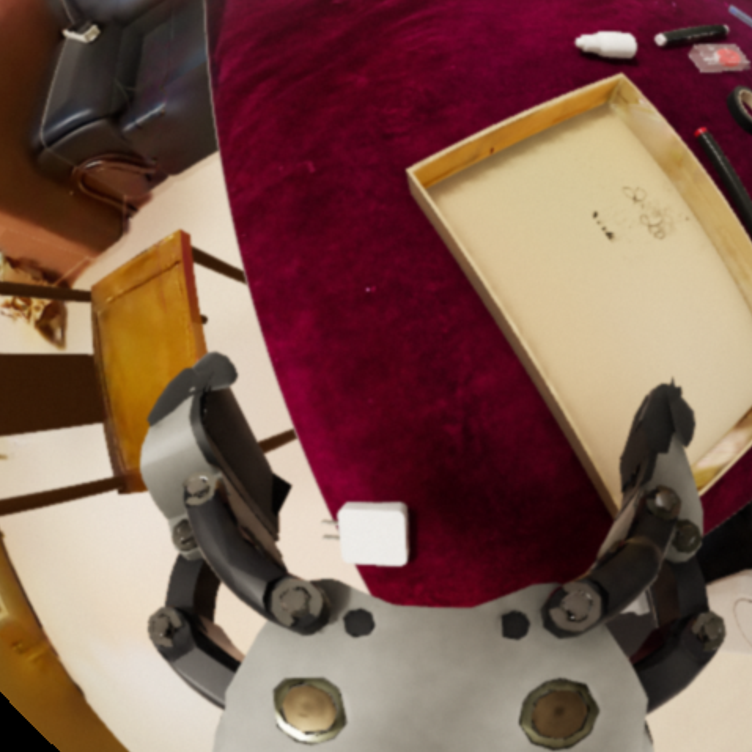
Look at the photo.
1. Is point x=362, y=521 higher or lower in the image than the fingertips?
Lower.
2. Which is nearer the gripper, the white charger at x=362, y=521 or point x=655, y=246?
The white charger at x=362, y=521.
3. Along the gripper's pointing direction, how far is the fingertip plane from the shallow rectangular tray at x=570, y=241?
Around 169 millimetres.
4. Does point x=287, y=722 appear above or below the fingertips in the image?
Below.
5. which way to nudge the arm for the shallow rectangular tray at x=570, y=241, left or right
Right.
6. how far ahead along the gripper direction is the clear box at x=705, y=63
Around 306 millimetres.
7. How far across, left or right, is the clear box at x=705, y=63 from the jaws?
Right 285 millimetres.
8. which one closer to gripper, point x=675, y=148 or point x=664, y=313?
Point x=664, y=313.
